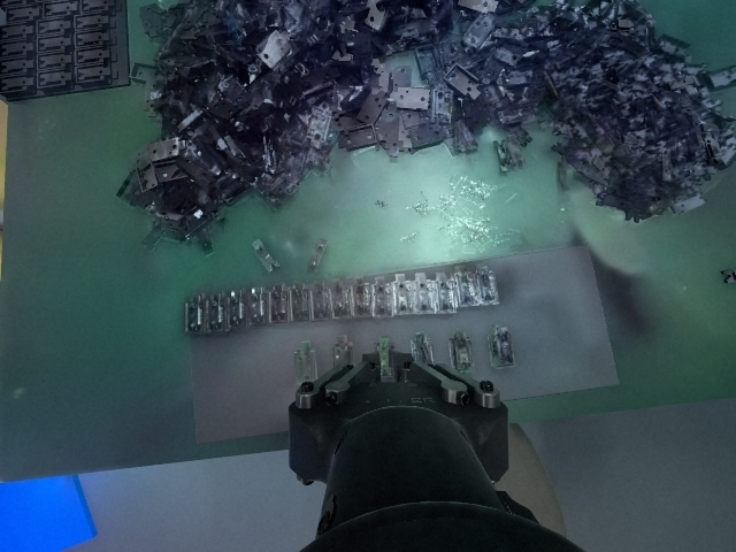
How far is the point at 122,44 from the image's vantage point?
27.1cm

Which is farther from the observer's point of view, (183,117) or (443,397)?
(183,117)

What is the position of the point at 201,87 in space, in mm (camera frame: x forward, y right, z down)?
(234, -151, -170)

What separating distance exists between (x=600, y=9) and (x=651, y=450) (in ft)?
4.225

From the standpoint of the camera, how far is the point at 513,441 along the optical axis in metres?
0.645

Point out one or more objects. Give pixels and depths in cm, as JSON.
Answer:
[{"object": "clear housing", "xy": [482, 291], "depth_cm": 23.4}, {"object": "grey board", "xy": [557, 312], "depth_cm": 23.9}]

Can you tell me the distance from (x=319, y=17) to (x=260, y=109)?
0.121 meters

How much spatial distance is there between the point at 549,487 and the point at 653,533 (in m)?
0.631

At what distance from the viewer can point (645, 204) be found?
244mm

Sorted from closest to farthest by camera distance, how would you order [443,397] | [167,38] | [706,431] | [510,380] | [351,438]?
[351,438], [443,397], [510,380], [167,38], [706,431]

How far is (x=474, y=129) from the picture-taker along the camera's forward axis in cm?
25.0

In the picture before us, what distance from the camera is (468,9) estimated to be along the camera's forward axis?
0.262m

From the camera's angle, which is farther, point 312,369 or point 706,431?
point 706,431

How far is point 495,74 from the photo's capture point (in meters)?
0.261

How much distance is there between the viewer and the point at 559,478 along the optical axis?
34.48 inches

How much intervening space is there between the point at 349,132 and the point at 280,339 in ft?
0.693

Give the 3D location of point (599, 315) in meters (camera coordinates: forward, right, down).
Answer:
(0.238, 0.213, 0.036)

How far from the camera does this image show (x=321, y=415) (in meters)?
0.103
